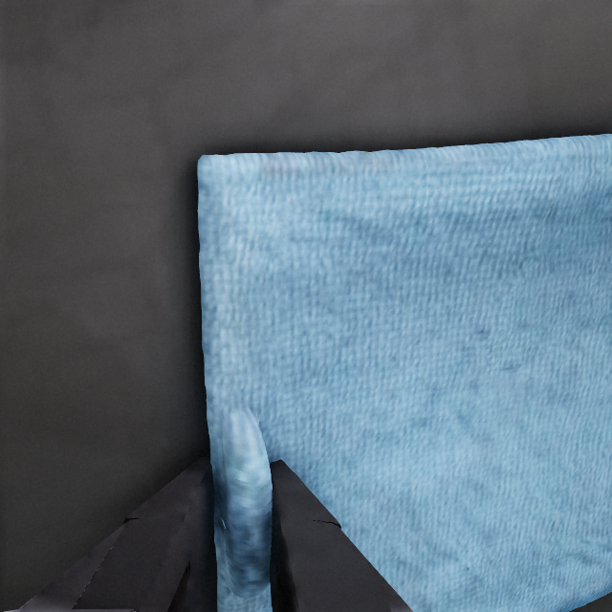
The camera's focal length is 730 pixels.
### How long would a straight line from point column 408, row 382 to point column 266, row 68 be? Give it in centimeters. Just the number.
8.0

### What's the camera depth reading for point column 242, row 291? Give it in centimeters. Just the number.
15.2

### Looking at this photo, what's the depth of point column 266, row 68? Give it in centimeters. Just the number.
14.6

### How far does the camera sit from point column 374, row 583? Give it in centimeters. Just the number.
12.3

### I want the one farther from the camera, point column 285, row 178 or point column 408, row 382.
point column 408, row 382

